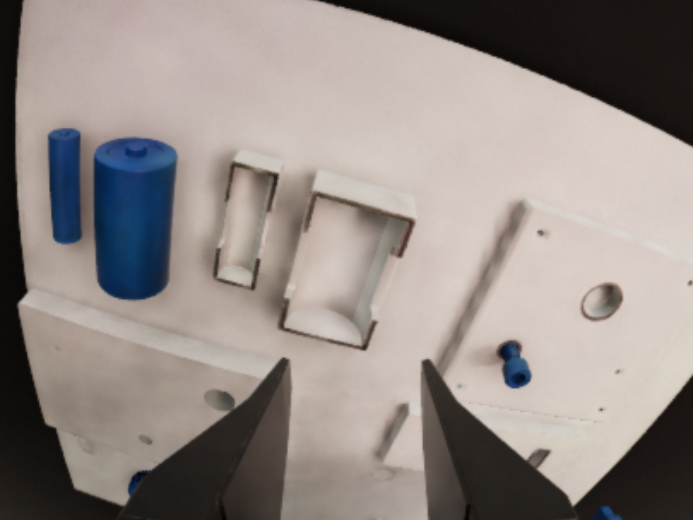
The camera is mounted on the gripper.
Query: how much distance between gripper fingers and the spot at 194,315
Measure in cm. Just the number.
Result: 10.6
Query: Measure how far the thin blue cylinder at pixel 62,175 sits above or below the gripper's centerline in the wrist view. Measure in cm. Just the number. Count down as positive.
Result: -6.7
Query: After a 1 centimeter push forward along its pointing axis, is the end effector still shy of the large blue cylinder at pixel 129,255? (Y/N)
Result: Y
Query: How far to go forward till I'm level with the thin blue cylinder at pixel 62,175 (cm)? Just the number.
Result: 3.2
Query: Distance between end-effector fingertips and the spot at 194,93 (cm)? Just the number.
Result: 12.0
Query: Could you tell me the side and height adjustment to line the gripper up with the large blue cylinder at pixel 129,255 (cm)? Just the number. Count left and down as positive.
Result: [8.7, -3.5]
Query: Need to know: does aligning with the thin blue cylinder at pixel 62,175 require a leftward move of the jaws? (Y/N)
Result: Y
